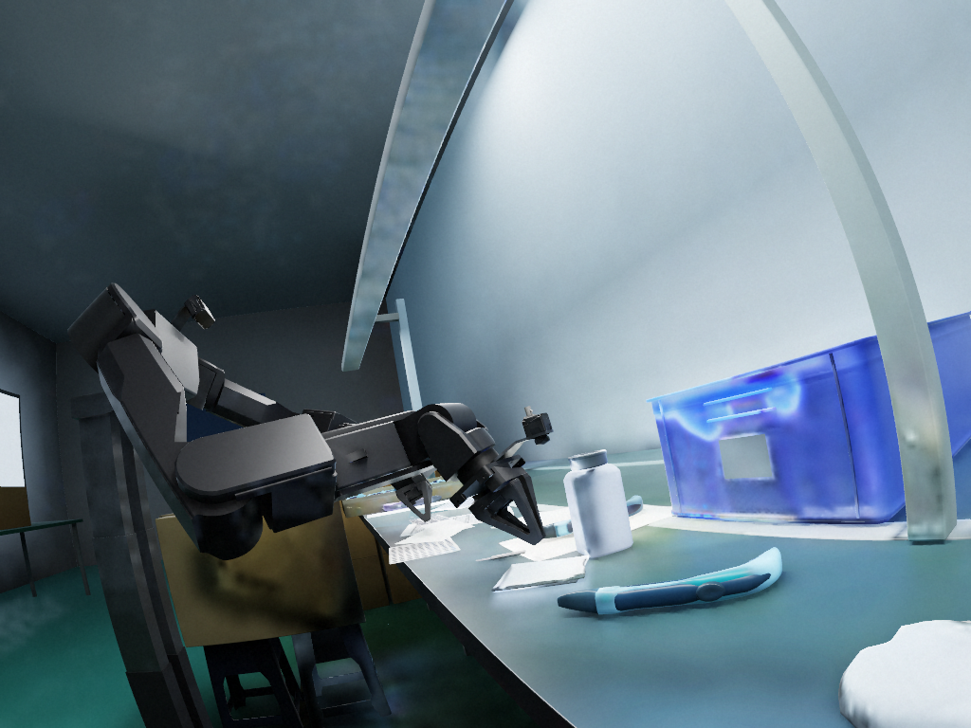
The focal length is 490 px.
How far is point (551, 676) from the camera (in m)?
0.277
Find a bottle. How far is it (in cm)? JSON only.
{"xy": [599, 501], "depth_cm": 55.4}
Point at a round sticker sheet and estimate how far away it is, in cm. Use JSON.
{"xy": [401, 552], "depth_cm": 80.0}
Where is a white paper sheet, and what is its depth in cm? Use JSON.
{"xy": [436, 533], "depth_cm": 93.5}
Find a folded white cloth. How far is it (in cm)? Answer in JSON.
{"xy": [568, 566], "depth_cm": 52.4}
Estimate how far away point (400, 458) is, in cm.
57.5
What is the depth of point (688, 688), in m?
0.217
